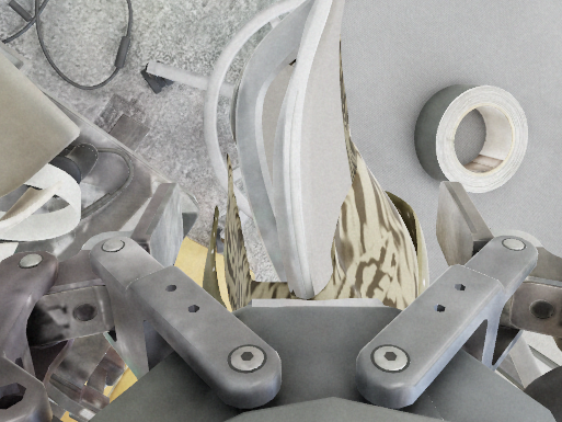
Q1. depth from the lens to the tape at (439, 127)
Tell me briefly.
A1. 610 millimeters from the camera.

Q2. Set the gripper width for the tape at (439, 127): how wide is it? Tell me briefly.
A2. Looks like 130 millimeters.

